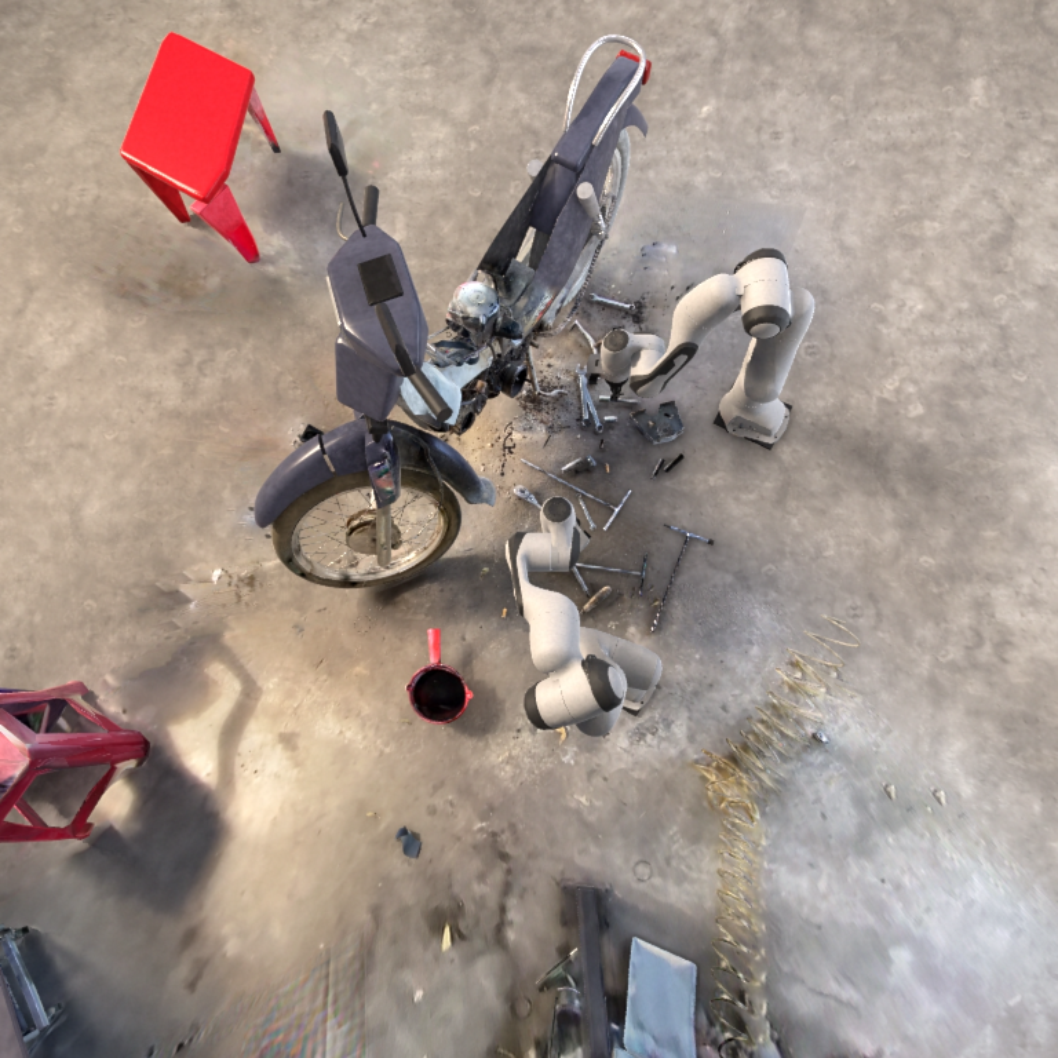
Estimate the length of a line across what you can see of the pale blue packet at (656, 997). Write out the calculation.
True size ≈ 18.0 cm
Edge pixels: (628, 997), (695, 997)
Apparent size = 695 - 628 = 67 px
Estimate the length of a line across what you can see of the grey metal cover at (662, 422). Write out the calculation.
True size ≈ 15.2 cm
Edge pixels: (638, 431), (680, 417)
Apparent size = √((680 - 638)² + (431 - 417)²) = 44 px
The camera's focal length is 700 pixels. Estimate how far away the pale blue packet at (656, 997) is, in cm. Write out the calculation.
Distance from the camera = focal length · true size / apparent size = 700 · 18.0 / 67 = 188.1 cm
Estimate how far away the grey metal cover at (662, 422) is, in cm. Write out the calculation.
Distance from the camera = focal length · true size / apparent size = 700 · 15.2 / 44 = 241.8 cm
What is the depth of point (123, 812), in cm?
209.8
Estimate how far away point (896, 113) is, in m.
2.58
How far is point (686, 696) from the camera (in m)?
2.08
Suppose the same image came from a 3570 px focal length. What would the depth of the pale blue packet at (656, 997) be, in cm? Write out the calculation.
Distance from the camera = focal length · true size / apparent size = 3570 · 18.0 / 67 = 959.1 cm
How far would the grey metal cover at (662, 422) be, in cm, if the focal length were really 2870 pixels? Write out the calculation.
Distance from the camera = focal length · true size / apparent size = 2870 · 15.2 / 44 = 991.5 cm
